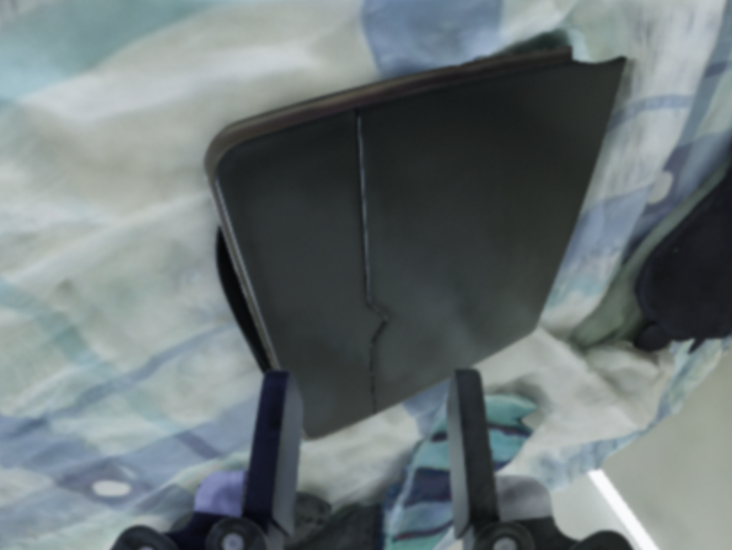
Q: By how much, and which way, is the black tablet off to the side of the gripper? Give it in centimeters. Reply in plain English.
A: The left-right offset of the black tablet with respect to the end effector is 1.4 cm right.
Q: Which way is the point at <419, 378> from the fingertips, left or right, and how far? Give it in centimeters. Reply in plain English.
A: The sideways correction needed to align the end effector with the point at <419, 378> is 2.7 cm right.
Q: Which direction and how far sideways to align the fingertips with the point at <555, 293>? Give it in centimeters. Reply in plain English.
A: The lateral offset of the point at <555, 293> from the gripper fingertips is 15.0 cm right.
Q: Along the direction of approach, how far does the point at <555, 293> lie ahead of the tips? Give it in centimeters. Reply in plain English.
A: Measured along the approach axis, the fingertips are short of the point at <555, 293> by 20.4 cm.
